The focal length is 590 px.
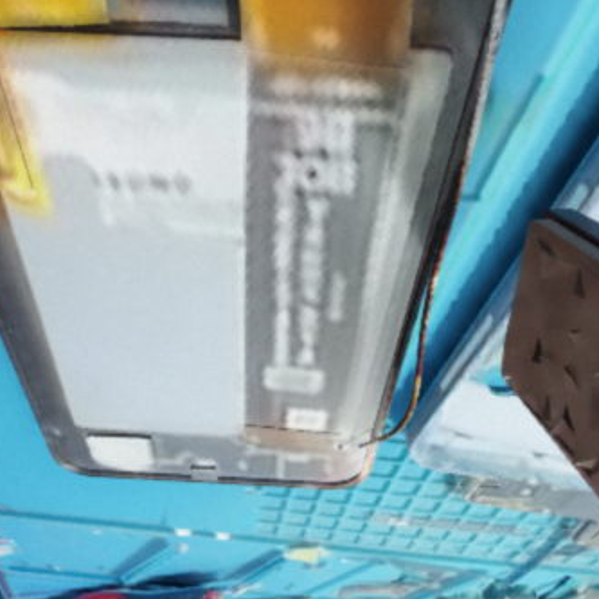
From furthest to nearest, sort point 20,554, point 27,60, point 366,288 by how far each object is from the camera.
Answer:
point 20,554
point 366,288
point 27,60

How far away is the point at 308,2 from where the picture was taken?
0.205ft

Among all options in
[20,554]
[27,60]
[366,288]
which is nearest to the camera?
[27,60]

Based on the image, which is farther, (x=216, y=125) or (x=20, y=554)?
(x=20, y=554)

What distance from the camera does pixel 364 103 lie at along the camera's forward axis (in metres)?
0.071

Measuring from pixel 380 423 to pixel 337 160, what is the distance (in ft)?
0.207

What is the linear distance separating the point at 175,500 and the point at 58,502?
3.5 cm

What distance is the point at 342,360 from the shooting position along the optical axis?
10.4 cm

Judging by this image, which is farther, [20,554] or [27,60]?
[20,554]

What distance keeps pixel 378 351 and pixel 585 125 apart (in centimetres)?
4.7

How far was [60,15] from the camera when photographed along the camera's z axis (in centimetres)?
6.2

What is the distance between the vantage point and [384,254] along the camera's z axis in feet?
0.290

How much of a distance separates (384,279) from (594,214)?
0.032 metres

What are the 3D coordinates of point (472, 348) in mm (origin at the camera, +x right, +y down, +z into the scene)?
(29, 8, 106)

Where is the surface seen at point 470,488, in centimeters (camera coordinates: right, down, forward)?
(4.0, 4.5, 14.7)

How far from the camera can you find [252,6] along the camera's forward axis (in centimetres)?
6.2

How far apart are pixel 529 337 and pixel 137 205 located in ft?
0.176

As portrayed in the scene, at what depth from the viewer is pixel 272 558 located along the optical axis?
0.190 m

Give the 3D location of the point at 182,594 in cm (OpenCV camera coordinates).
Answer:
(-3.9, 9.8, 19.5)

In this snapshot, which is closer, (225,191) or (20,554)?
(225,191)

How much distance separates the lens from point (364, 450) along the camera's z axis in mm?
131

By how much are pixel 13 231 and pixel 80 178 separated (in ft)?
0.051

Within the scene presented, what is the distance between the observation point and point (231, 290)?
3.67 inches
